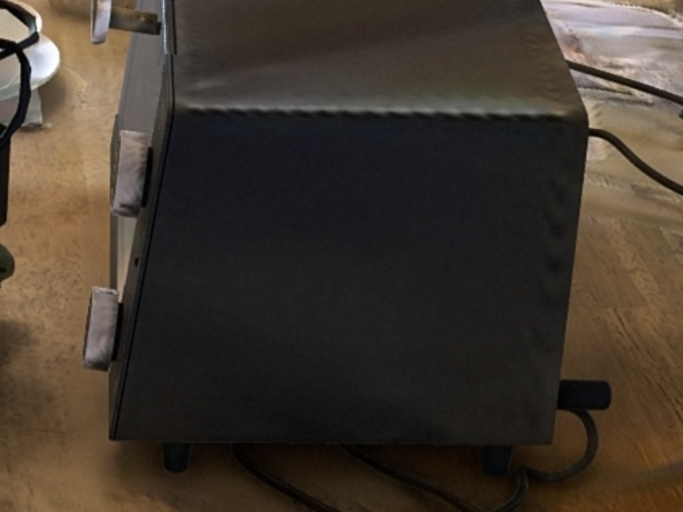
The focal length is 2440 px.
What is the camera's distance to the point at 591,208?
1568mm

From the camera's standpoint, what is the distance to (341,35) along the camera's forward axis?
4.110ft

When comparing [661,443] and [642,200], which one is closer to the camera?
[661,443]

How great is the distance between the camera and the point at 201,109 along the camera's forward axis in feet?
3.810

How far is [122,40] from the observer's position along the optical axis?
1.774 m

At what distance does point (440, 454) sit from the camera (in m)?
1.287

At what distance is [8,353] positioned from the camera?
1.353 meters

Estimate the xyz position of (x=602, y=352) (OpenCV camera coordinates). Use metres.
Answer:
(0.149, 0.055, 1.398)

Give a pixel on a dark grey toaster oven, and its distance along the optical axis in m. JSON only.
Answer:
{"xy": [258, 139], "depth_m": 1.164}

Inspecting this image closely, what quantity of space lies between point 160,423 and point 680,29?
76.3cm

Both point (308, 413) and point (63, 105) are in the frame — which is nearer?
point (308, 413)

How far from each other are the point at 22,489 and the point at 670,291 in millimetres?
444

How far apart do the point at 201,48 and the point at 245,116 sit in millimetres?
79

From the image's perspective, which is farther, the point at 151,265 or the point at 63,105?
the point at 63,105

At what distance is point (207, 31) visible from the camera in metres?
1.247

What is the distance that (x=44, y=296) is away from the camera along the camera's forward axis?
1415mm

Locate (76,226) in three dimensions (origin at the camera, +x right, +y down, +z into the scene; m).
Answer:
(-0.163, -0.019, 1.500)

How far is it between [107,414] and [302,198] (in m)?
0.196
